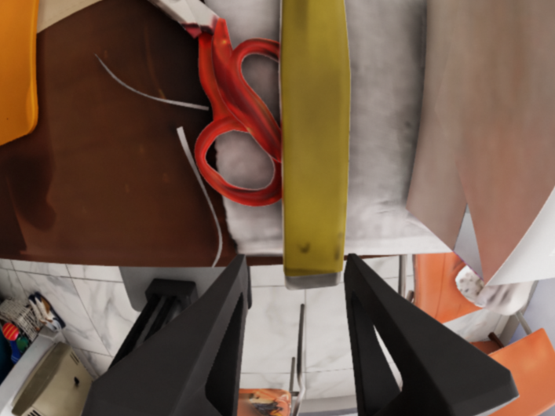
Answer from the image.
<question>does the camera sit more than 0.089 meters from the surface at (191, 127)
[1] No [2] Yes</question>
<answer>2</answer>
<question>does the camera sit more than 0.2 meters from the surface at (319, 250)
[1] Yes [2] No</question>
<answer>2</answer>
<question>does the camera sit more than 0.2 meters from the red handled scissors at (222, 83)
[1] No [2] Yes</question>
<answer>1</answer>
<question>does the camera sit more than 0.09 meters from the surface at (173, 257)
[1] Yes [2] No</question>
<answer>1</answer>
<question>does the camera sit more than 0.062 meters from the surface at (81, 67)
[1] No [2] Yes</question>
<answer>2</answer>
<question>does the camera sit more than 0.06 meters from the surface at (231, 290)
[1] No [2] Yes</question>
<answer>2</answer>
